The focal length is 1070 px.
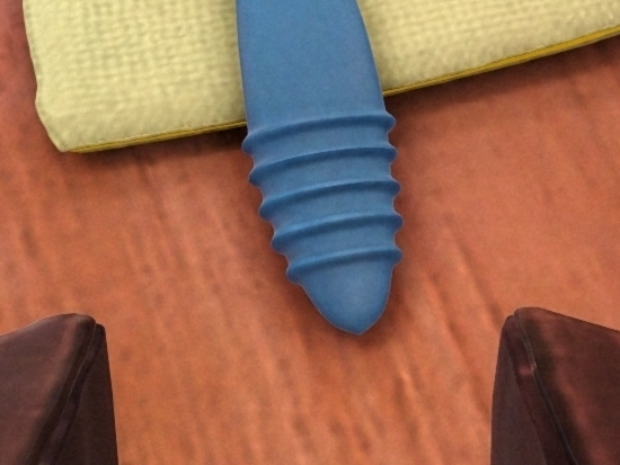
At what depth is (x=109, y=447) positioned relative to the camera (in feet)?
0.337

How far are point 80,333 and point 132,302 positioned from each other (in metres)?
0.075

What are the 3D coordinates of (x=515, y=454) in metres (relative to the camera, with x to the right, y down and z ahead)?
(0.017, 0.018, 0.088)

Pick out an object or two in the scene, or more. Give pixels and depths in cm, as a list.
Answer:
- spoon (336, 226): 16.0 cm

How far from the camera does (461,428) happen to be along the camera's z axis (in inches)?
6.34

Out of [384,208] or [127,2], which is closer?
[384,208]

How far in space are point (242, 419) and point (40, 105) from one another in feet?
0.210

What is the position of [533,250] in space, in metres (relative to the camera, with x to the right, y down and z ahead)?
(0.036, 0.003, 0.174)

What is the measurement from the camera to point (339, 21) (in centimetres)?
17.1

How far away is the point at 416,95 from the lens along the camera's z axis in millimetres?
189

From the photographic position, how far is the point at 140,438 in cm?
16.3

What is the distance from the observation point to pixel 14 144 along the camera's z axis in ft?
0.620

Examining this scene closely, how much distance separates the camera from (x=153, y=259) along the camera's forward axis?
0.177 metres

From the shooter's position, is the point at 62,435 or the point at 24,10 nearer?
the point at 62,435

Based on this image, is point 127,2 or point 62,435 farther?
point 127,2

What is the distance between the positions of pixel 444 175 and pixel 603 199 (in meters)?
0.027

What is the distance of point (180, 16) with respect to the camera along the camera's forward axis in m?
0.190
